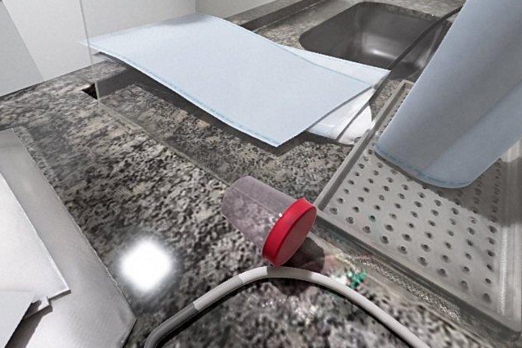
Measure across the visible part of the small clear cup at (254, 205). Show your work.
Physical size ≈ 4.1 cm
Edge pixels: (238, 230), (268, 186)
Size in the image = √((268 − 238)² + (230 − 186)²) = 53 px
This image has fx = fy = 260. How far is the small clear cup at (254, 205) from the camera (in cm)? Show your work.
Depth = focal length × physical size / size in the image = 260 × 4.1 / 53 = 20.1 cm
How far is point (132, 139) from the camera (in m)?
0.285
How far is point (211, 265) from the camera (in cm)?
19.8
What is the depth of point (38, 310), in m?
0.160
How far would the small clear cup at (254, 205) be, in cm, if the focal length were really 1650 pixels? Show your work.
Depth = focal length × physical size / size in the image = 1650 × 4.1 / 53 = 127.6 cm
